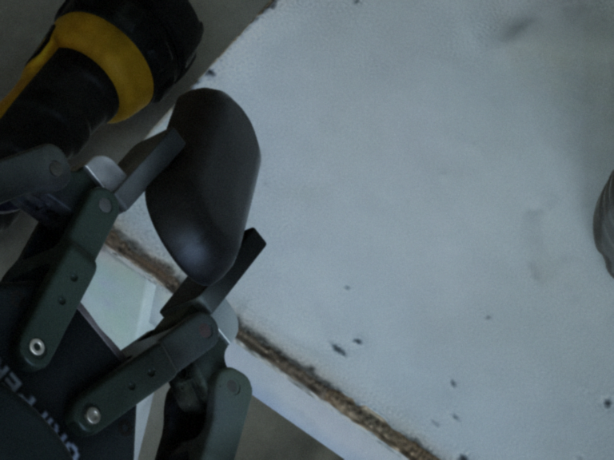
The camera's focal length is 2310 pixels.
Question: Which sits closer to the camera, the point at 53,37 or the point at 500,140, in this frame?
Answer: the point at 500,140

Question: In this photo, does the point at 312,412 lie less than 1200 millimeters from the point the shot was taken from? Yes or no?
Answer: yes

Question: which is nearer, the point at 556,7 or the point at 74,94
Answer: the point at 556,7

